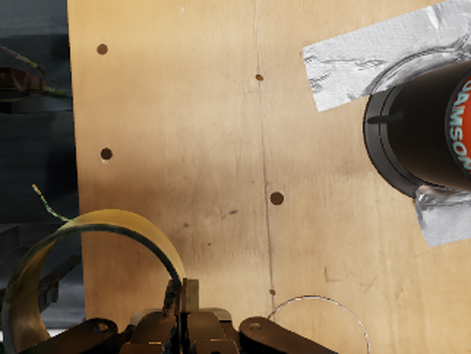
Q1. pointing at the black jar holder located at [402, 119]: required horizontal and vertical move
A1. 138 millimetres to the right and 93 millimetres up

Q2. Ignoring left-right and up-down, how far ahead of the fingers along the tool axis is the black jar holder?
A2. Roughly 47 millimetres

